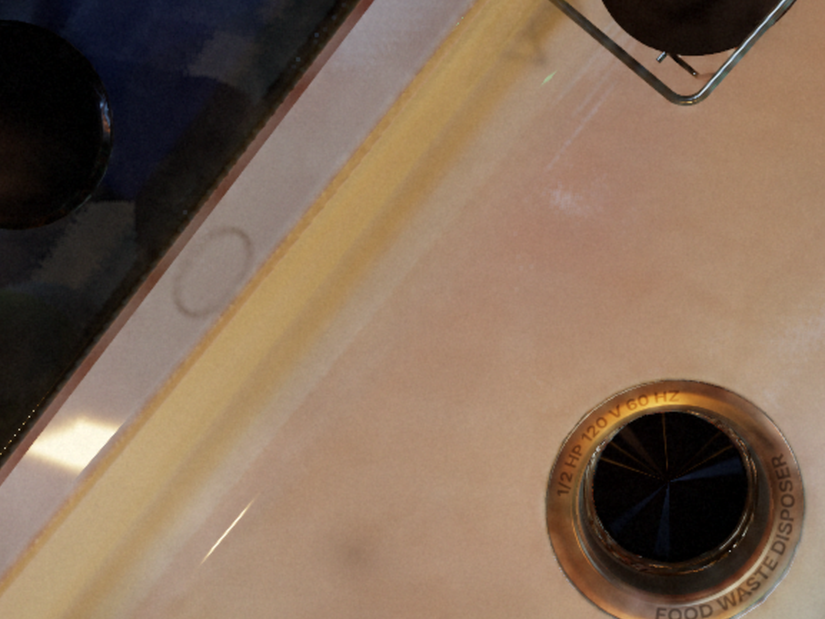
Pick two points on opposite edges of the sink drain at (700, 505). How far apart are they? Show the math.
Real size ≈ 11.4 cm
Endpoints: (546, 505), (803, 505)
Size in pixels = 803 - 546 = 257 px
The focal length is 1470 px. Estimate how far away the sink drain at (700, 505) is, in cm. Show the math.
Depth = focal length * real size / size in pixels = 1470 * 11.4 / 257 = 65.2 cm
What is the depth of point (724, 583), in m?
0.668
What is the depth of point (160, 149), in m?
0.411
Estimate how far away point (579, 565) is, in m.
0.664
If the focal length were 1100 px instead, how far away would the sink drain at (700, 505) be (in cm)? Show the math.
Depth = focal length * real size / size in pixels = 1100 * 11.4 / 257 = 48.8 cm
